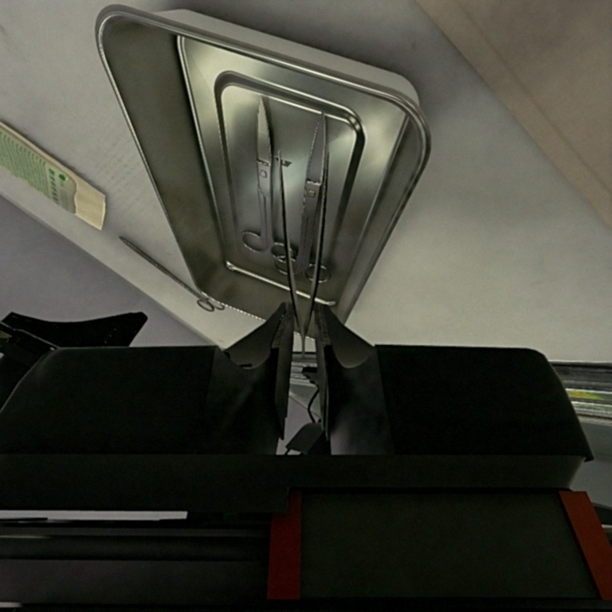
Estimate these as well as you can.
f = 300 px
[request] The long metal needle holder @ (170, 274) within 56 cm of the fingers' ends?
[reply] Yes.
[request] How far must the jaws travel forward to reach the level of the metal scissors @ (315, 191)?
[reply] 8.9 cm.
[request] Relative to my fingertips, how far to the side is the metal scissors @ (315, 191)?
[reply] Right 0.6 cm.
